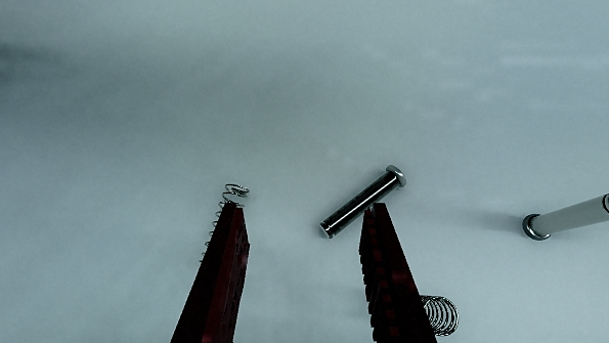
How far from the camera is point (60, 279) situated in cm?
19.5

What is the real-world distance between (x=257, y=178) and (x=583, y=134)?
227 millimetres

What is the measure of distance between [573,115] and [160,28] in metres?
0.321

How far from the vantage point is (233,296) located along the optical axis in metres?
0.090

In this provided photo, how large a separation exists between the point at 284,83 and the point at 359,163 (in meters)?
0.084

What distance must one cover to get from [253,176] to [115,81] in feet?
0.445

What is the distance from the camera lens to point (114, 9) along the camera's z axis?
0.886 feet

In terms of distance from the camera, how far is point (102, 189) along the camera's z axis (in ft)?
0.702

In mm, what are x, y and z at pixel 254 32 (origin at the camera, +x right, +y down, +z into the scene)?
(-40, -112, 257)

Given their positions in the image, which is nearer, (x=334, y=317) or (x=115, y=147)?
(x=334, y=317)

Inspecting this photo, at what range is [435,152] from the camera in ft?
0.709

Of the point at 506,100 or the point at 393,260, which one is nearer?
the point at 393,260

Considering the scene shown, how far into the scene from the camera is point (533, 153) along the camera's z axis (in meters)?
0.214

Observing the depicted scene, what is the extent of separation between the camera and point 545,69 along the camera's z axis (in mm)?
237

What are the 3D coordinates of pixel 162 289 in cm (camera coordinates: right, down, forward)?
(-8.6, 7.1, 19.1)

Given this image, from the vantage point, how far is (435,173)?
0.211 meters

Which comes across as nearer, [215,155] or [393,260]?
[393,260]
